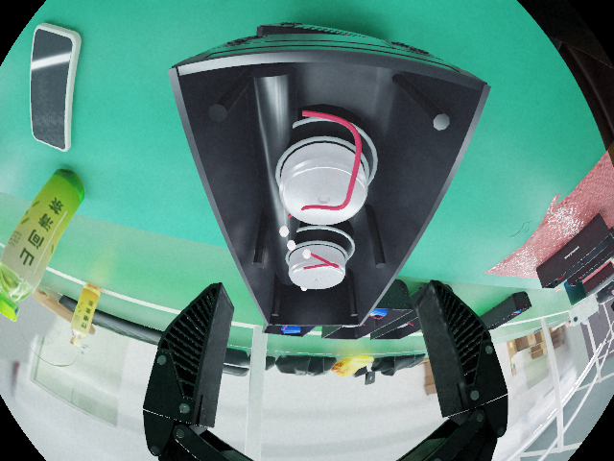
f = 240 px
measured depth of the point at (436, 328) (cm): 10.1
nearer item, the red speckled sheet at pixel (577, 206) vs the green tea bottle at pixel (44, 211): green tea bottle
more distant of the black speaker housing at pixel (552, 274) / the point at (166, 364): black speaker housing at pixel (552, 274)
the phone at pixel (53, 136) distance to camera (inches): 5.8
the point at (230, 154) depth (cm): 9.8
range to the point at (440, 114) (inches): 2.5
